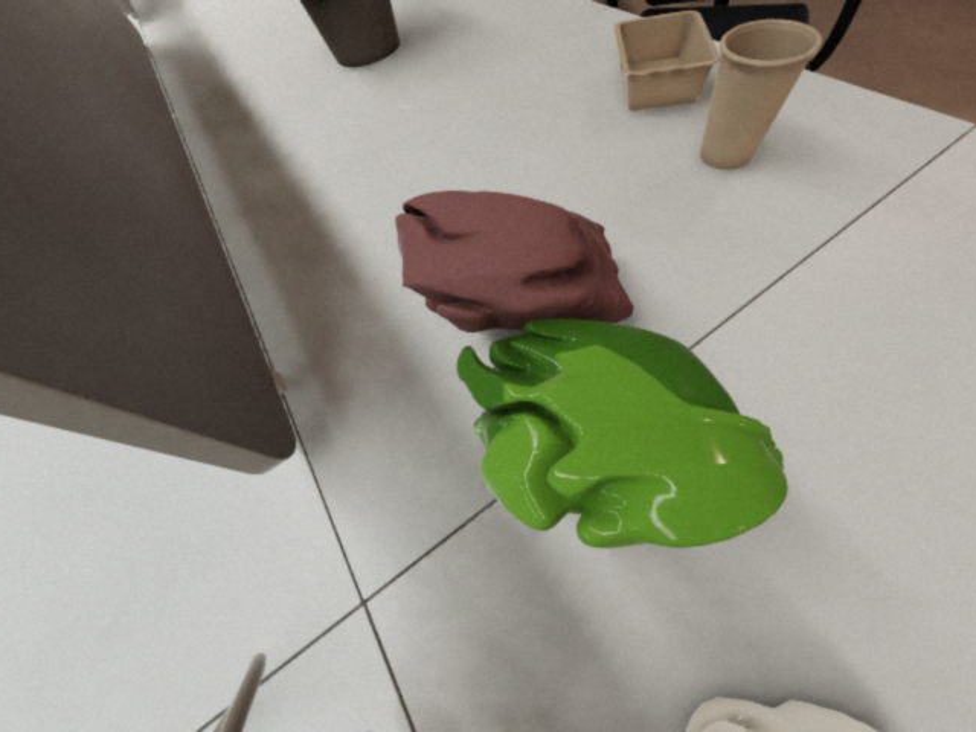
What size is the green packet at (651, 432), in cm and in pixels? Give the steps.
Actual size ≈ 13.2 cm
Endpoints: (477, 435), (769, 430)
Size in the image = √((769 − 477)² + (435 − 430)²) = 292 px
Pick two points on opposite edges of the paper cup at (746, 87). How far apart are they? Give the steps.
Actual size ≈ 6.7 cm
Endpoints: (717, 70), (780, 108)
Size in the image = √((780 − 717)² + (108 − 70)²) = 74 px
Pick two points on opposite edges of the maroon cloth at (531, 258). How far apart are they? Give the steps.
Actual size ≈ 14.1 cm
Endpoints: (402, 263), (611, 256)
Size in the image = √((611 − 402)² + (263 − 256)²) = 209 px
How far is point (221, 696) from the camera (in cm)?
21.5
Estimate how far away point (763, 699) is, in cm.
18.3
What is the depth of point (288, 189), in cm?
46.3
